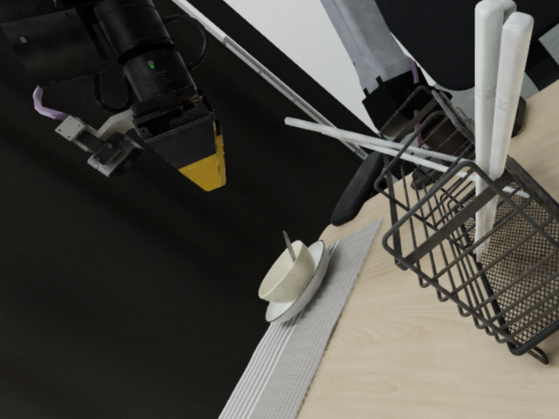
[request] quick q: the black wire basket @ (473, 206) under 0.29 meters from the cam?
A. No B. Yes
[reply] B.
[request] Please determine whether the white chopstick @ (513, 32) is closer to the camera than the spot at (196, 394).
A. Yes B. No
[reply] A.
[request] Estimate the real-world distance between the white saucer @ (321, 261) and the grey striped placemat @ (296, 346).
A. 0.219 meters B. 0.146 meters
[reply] B.
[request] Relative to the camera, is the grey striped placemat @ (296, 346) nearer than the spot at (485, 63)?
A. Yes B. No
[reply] B.
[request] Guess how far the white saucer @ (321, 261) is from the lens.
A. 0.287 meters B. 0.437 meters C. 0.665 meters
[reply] C.
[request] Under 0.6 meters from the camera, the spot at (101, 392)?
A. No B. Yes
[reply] A.
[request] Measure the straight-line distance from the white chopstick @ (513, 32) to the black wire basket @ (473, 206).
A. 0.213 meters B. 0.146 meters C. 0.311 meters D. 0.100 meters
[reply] D.
